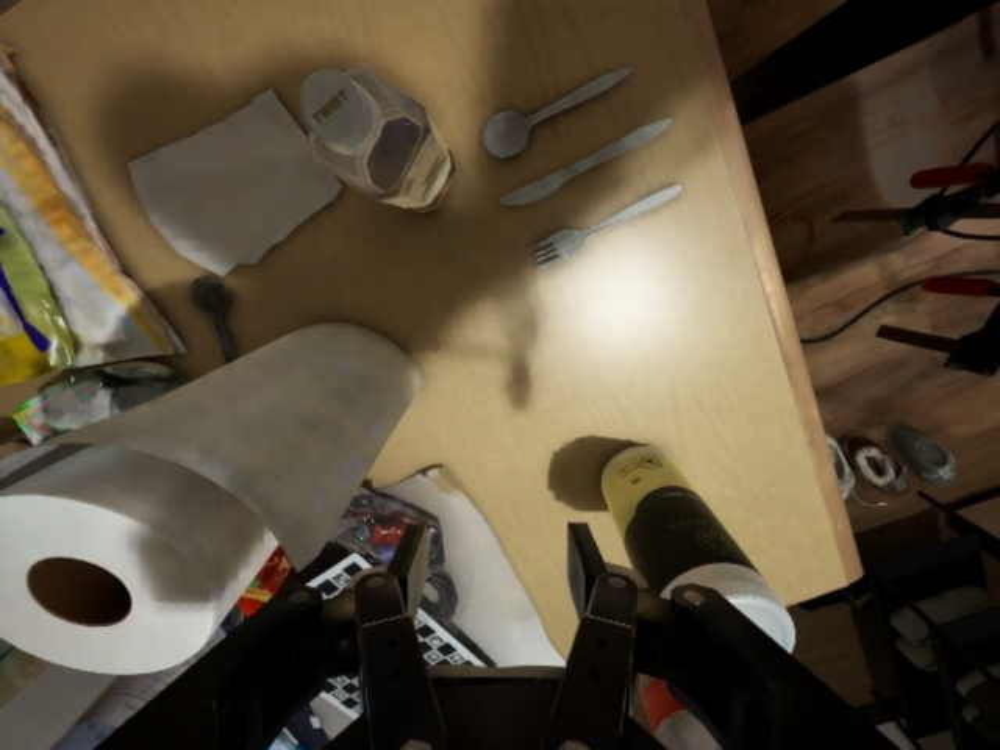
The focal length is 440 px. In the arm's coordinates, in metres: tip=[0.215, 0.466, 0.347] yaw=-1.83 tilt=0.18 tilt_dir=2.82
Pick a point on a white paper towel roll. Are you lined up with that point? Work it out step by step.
White paper towel roll: at (152, 533)
Spot straight below the gripper: (502, 351)
Offset right in the picture ≈ -0.150 m
Offset up in the picture ≈ -0.010 m
Picture right, in the arm's axes = (cos(yaw), sin(yaw)) = (cos(-1.83), sin(-1.83)) = (-0.256, -0.967)
Picture up, in the arm's axes = (-sin(yaw), cos(yaw)) = (0.967, -0.256)
Move = offset right × picture right + offset up × picture up = -0.150 × (-0.256, -0.967) + (-0.010) × (0.967, -0.256) = (0.029, 0.148) m
New position = tip + move = (0.215, 0.466) + (0.029, 0.148) = (0.244, 0.614) m
Distance to move = √(0.029² + 0.148²) = 0.151 m
Lined up (within 0.02 m)? 0.151 ≥ 0.02, so no
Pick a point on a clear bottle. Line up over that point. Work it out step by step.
Clear bottle: at (416, 152)
Spot straight below the gripper: (502, 351)
Offset right in the picture ≈ -0.048 m
Offset up in the picture ≈ 0.158 m
Picture right, in the arm's axes = (cos(yaw), sin(yaw)) = (cos(-1.83), sin(-1.83)) = (-0.256, -0.967)
Picture up, in the arm's axes = (-sin(yaw), cos(yaw)) = (0.967, -0.256)
Move = offset right × picture right + offset up × picture up = -0.048 × (-0.256, -0.967) + 0.158 × (0.967, -0.256) = (0.165, 0.006) m
New position = tip + move = (0.215, 0.466) + (0.165, 0.006) = (0.380, 0.472) m
Distance to move = √(0.165² + 0.006²) = 0.165 m
Lined up before the move (within 0.02 m)? 0.165 ≥ 0.02, so no
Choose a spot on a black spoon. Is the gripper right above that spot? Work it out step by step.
Black spoon: at (213, 299)
Spot straight below the gripper: (502, 351)
Offset right in the picture ≈ -0.287 m
Offset up in the picture ≈ 0.053 m
Picture right, in the arm's axes = (cos(yaw), sin(yaw)) = (cos(-1.83), sin(-1.83)) = (-0.256, -0.967)
Picture up, in the arm's axes = (-sin(yaw), cos(yaw)) = (0.967, -0.256)
Move = offset right × picture right + offset up × picture up = -0.287 × (-0.256, -0.967) + 0.053 × (0.967, -0.256) = (0.125, 0.264) m
New position = tip + move = (0.215, 0.466) + (0.125, 0.264) = (0.340, 0.730) m
Distance to move = √(0.125² + 0.264²) = 0.292 m
Lined up (within 0.02 m)? 0.292 ≥ 0.02, so no
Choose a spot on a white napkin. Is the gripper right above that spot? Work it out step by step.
White napkin: at (205, 216)
Spot straight below the gripper: (502, 351)
Offset right in the picture ≈ -0.279 m
Offset up in the picture ≈ 0.131 m
Picture right, in the arm's axes = (cos(yaw), sin(yaw)) = (cos(-1.83), sin(-1.83)) = (-0.256, -0.967)
Picture up, in the arm's axes = (-sin(yaw), cos(yaw)) = (0.967, -0.256)
Move = offset right × picture right + offset up × picture up = -0.279 × (-0.256, -0.967) + 0.131 × (0.967, -0.256) = (0.198, 0.236) m
New position = tip + move = (0.215, 0.466) + (0.198, 0.236) = (0.413, 0.702) m
Distance to move = √(0.198² + 0.236²) = 0.308 m
Lined up (within 0.02 m)? 0.308 ≥ 0.02, so no
